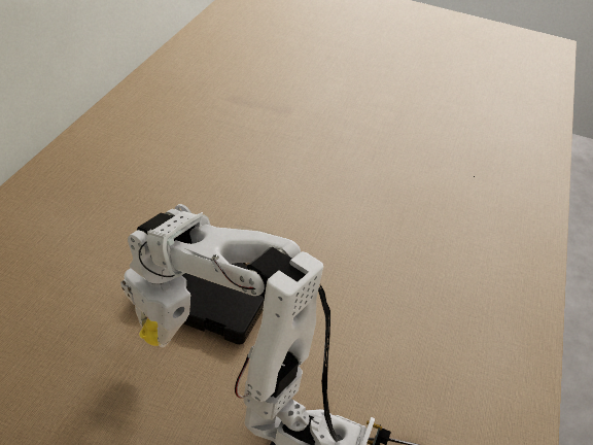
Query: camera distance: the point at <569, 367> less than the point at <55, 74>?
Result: no
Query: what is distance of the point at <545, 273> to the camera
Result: 37.0 inches
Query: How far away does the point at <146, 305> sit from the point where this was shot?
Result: 26.2 inches
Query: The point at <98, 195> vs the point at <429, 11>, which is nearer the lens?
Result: the point at <98, 195>
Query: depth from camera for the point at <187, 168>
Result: 40.8 inches
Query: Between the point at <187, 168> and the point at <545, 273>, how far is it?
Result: 21.8 inches
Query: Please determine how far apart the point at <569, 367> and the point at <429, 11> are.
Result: 39.2 inches
